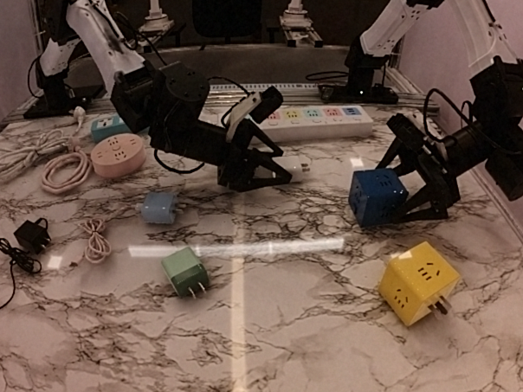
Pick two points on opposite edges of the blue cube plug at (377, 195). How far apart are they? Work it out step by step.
Physical span ≈ 7.8 cm
Endpoints: (375, 168), (380, 224)
Span in the image = √((380 − 375)² + (224 − 168)²) = 56 px
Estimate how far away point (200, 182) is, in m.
0.493
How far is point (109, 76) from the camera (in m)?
0.391
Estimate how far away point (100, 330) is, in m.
0.275
